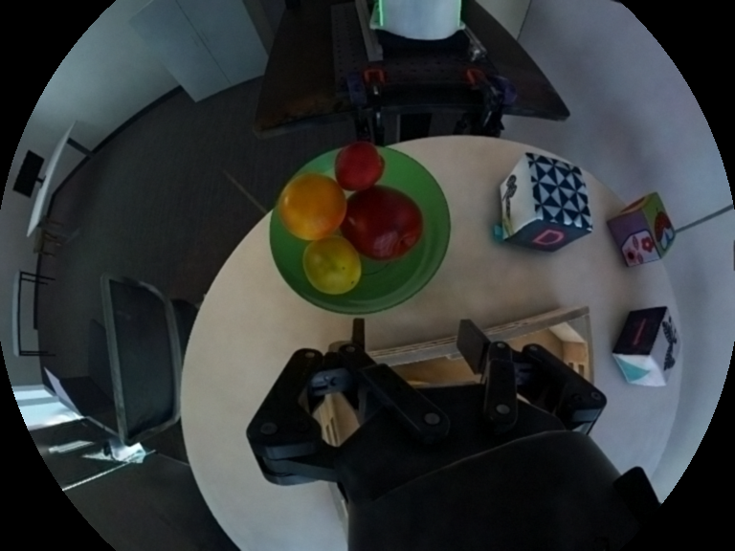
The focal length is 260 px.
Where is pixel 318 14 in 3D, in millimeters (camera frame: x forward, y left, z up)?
(430, 134, 707)

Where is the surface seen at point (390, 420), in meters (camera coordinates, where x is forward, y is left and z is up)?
(0.077, -0.008, -0.049)

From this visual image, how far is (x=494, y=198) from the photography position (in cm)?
28.6

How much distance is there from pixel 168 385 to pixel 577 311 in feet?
3.023

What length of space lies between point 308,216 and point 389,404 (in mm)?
155

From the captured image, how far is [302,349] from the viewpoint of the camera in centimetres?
11.4

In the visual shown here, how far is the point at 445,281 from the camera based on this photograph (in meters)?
0.275

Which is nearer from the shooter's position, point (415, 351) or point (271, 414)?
point (271, 414)

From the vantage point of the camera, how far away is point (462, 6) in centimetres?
40.8

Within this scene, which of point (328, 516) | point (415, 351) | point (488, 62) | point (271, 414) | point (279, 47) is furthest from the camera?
point (279, 47)

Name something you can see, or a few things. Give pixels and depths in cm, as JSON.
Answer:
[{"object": "toy cube", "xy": [635, 344], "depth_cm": 19.1}, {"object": "patterned toy block", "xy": [546, 185], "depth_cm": 19.7}, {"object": "yellow orange fruit", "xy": [314, 197], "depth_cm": 19.1}, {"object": "small yellow fruit", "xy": [327, 253], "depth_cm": 20.8}, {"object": "red fruit", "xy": [355, 166], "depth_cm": 19.5}]

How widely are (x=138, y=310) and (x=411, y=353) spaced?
27.98 inches

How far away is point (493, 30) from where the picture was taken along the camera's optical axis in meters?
0.378

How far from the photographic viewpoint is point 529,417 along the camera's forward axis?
0.071 metres

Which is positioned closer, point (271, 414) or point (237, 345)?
point (271, 414)

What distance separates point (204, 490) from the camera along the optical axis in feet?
0.814

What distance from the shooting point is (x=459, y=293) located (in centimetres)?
27.1

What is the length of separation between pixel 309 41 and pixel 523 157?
21.05 inches
